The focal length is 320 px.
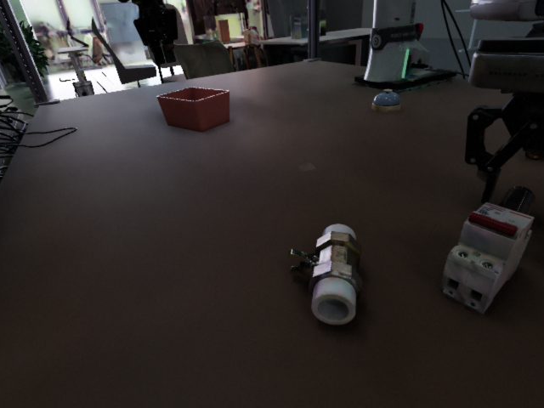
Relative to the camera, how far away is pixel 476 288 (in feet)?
0.829

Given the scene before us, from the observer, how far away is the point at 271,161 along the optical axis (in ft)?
1.816

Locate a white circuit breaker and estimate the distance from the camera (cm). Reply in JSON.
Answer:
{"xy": [483, 240], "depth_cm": 25.1}

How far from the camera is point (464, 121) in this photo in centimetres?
65.6

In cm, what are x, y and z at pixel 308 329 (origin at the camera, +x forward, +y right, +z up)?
(25.9, 2.9, -10.0)

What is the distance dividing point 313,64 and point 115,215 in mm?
1305

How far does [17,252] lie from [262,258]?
0.958 feet

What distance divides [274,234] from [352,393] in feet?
0.624

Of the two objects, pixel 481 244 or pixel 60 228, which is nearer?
pixel 481 244

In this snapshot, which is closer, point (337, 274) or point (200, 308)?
point (337, 274)

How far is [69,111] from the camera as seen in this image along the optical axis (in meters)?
1.009

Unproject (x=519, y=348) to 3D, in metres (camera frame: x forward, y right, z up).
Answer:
(0.233, 0.177, -0.103)

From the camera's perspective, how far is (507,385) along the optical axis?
0.693ft

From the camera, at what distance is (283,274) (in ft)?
1.031

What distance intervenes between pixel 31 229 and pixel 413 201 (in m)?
0.496

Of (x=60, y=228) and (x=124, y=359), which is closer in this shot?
(x=124, y=359)

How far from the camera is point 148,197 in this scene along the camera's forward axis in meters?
0.474

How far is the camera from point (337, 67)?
1356mm
